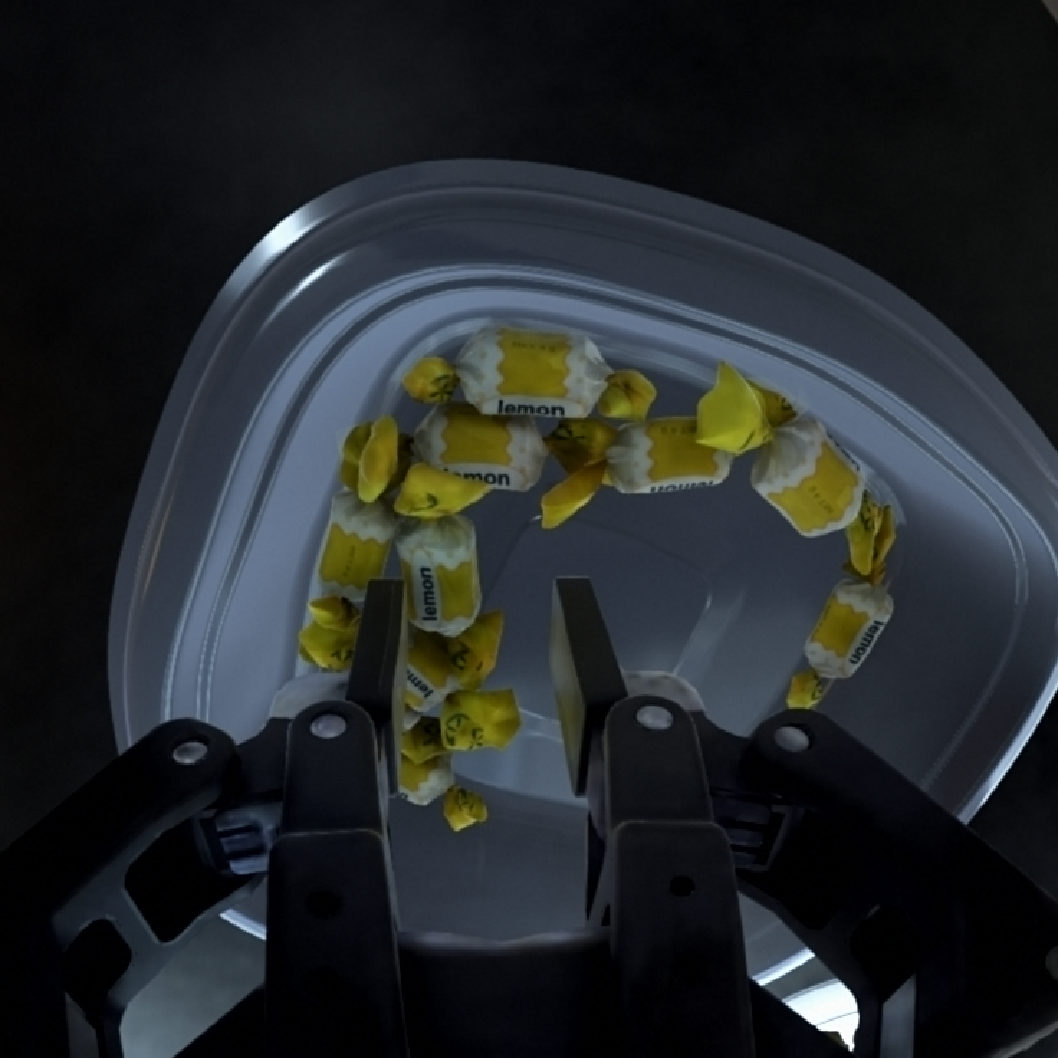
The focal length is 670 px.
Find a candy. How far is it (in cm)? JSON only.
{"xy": [502, 352], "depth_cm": 11.3}
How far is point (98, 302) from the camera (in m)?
0.129
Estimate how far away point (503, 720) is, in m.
0.146
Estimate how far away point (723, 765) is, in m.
0.081
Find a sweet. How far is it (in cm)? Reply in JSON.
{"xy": [452, 559], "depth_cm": 13.0}
